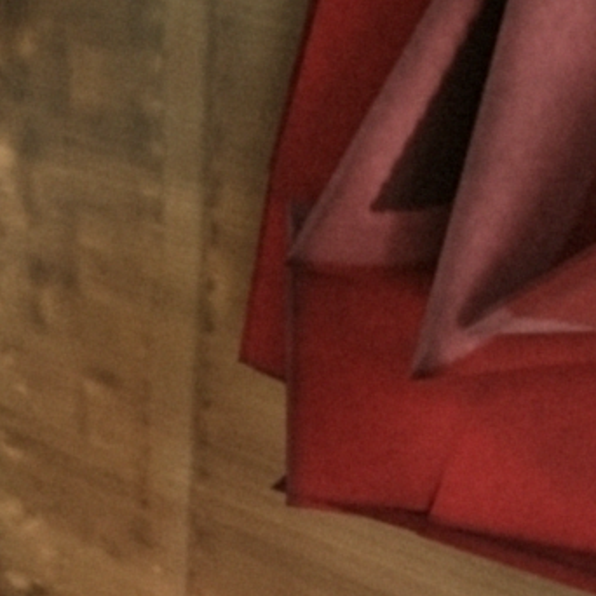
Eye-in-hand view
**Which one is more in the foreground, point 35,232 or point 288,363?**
Point 288,363

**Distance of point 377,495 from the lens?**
17.0 centimetres

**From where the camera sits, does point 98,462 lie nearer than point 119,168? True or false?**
False

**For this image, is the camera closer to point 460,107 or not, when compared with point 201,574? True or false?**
True

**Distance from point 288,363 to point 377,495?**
5.0 centimetres

